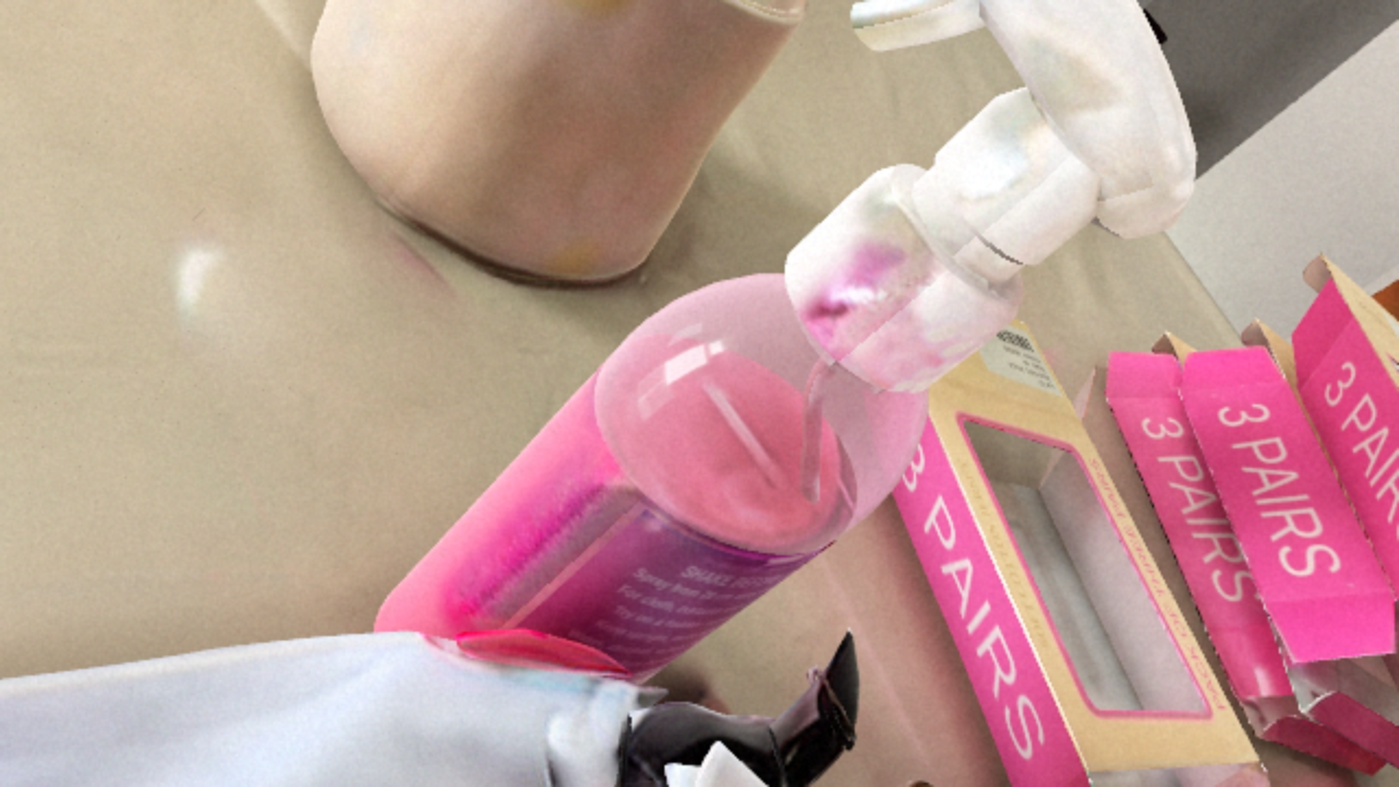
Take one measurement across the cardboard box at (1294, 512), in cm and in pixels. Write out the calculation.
Real span ≈ 19.7 cm
Edges: (1231, 347), (1391, 764)
Span in the image = √((1391 - 1231)² + (764 - 347)²) = 447 px
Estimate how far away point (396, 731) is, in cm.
15.1
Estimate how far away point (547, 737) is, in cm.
16.7
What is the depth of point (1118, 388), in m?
0.53
